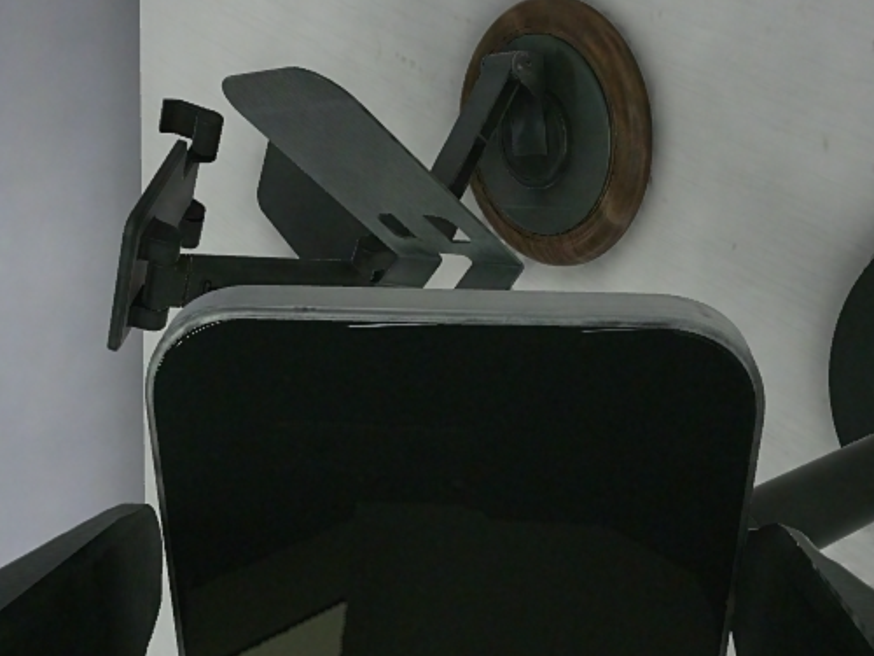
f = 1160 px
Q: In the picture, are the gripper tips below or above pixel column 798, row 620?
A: above
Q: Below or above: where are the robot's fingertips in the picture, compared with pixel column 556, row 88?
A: below
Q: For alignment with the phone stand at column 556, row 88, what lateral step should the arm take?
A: 1.1 inches to the right
